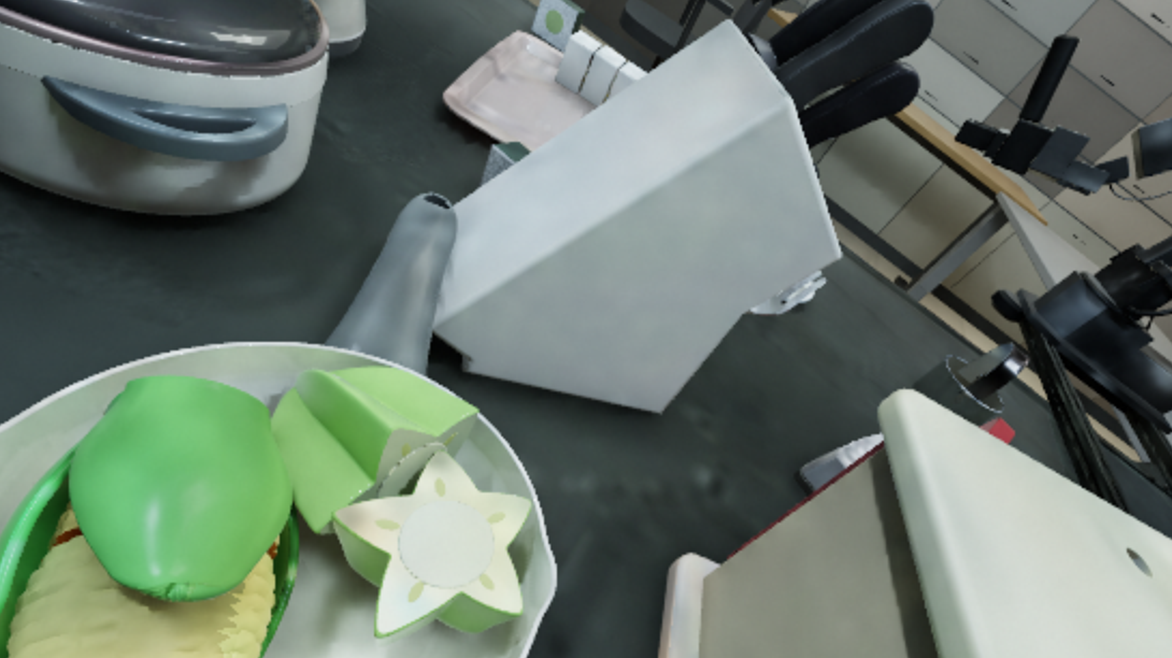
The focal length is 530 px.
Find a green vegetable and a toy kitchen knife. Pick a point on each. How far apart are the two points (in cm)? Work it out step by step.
Green vegetable: pixel (173, 450), depth: about 10.3 cm
Toy kitchen knife: pixel (893, 39), depth: about 17.4 cm
Gap across the image: about 21.5 cm
Depth gap = 17.4 - 10.3 = 7.1 cm
Distance = sqrt(gap across the image^2 + depth gap^2) = sqrt(21.5^2 + 7.1^2) = 22.6 cm
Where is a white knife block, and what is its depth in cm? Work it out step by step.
Pixel: (547, 252)
Edges: (464, 371), (805, 139)
Apparent size = sqrt((805 - 464)^2 + (371 - 139)^2) = 412 px
Real size: about 14.2 cm
Depth = focal length * real size / apparent size = 530 * 14.2 / 412 = 18.3 cm
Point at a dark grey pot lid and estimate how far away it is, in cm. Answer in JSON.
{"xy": [216, 11], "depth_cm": 16.3}
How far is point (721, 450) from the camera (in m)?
0.26
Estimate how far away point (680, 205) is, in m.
0.17
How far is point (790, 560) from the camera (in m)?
0.15
